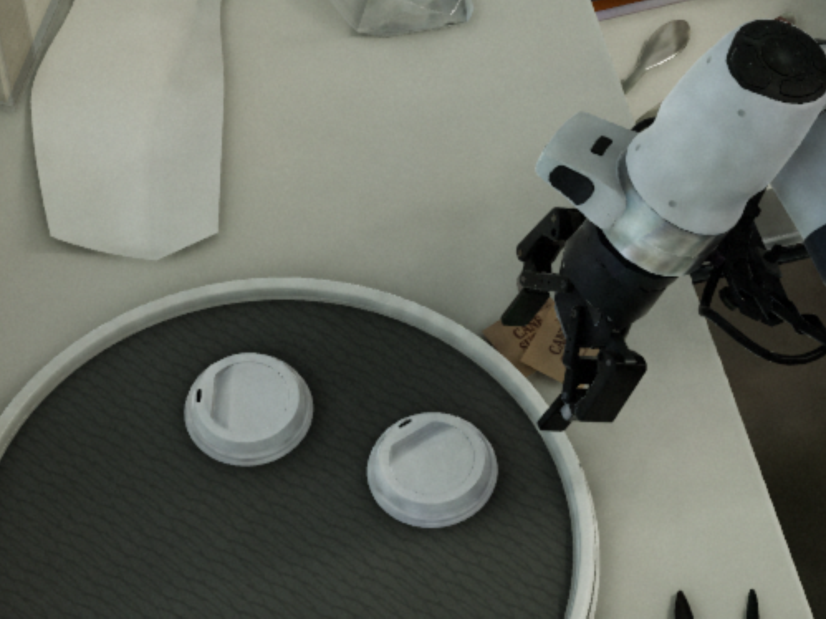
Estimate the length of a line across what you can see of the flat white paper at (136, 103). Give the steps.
Real size: about 15.3 cm
Edge pixels: (31, 96), (223, 110)
Size in pixels = sqrt((223 - 31)^2 + (110 - 96)^2) = 193 px
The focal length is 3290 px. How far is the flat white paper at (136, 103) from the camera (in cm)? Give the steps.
Distance = focal length * real size / size in pixels = 3290 * 15.3 / 193 = 260.8 cm
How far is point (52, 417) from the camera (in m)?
2.377
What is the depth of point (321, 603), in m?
2.292
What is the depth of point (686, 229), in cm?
214.9
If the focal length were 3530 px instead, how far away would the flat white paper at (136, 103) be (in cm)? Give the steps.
Distance = focal length * real size / size in pixels = 3530 * 15.3 / 193 = 279.8 cm
